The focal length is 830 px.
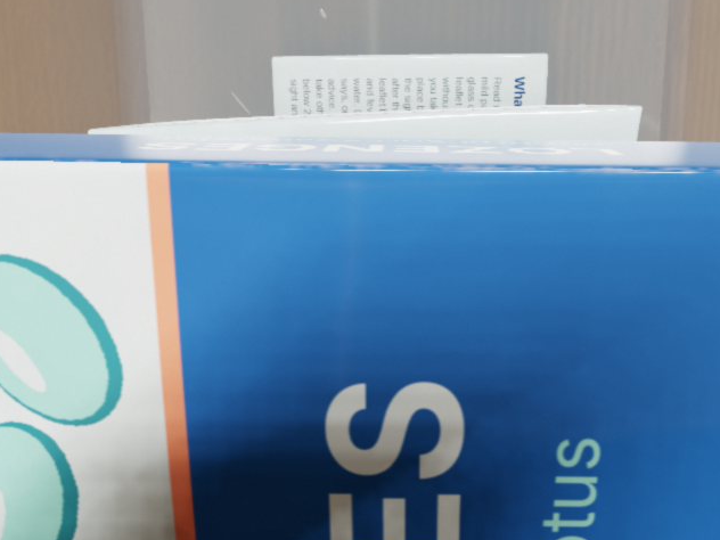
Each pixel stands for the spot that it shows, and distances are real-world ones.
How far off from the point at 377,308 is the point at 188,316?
0.047ft

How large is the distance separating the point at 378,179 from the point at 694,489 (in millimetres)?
35

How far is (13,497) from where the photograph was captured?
0.224ft

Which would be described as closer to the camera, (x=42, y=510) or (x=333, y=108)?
(x=42, y=510)

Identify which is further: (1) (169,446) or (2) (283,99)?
(2) (283,99)

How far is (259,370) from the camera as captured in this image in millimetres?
64

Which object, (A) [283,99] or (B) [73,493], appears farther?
(A) [283,99]

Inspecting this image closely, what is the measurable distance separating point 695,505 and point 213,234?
44mm

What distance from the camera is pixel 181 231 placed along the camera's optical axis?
0.204ft

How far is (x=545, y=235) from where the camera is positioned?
0.200 feet

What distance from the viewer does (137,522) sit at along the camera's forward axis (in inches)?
2.67

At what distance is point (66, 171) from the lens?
0.062m

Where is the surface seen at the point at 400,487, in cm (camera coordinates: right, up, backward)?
(0.3, -1.7, -6.6)

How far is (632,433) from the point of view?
6.4 cm

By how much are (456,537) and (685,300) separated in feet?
0.086

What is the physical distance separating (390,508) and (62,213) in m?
0.034

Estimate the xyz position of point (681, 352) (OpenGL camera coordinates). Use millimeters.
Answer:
(25, -6, -62)

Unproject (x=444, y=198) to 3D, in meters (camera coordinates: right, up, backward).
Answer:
(0.006, 0.005, -0.061)

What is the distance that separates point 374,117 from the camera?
0.392 feet

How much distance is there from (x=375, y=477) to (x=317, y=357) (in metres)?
0.011

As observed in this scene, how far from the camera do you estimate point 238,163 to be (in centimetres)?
6.1
